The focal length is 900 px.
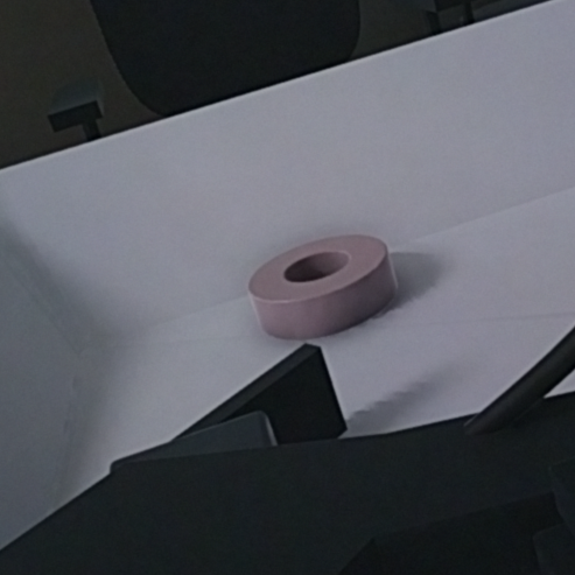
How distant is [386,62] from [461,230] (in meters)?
0.11

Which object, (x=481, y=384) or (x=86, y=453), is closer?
(x=481, y=384)

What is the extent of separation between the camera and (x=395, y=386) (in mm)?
301

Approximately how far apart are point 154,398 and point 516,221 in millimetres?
176

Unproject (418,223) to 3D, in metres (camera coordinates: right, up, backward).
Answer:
(0.061, 0.030, -0.416)

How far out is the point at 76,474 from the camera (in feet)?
1.03

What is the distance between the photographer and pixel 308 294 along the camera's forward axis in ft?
1.14

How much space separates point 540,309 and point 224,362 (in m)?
0.12

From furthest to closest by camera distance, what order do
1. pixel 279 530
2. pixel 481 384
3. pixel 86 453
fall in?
pixel 86 453
pixel 481 384
pixel 279 530

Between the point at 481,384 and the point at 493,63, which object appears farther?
the point at 493,63

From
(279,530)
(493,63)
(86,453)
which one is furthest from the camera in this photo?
(493,63)

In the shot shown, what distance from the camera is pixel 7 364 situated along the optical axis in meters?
0.36

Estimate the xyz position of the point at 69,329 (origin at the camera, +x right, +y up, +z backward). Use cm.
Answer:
(-9.7, -1.9, -41.6)

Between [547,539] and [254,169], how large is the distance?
1.029ft

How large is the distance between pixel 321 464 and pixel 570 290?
170 mm

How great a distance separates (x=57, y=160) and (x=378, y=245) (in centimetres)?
18.4

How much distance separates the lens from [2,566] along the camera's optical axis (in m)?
0.19

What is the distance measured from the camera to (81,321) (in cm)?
41.9

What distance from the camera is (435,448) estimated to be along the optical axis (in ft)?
0.60

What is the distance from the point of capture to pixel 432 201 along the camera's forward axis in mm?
421

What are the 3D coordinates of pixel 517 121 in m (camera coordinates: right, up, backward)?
(0.113, 0.082, -0.434)

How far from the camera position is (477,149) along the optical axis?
1.411ft
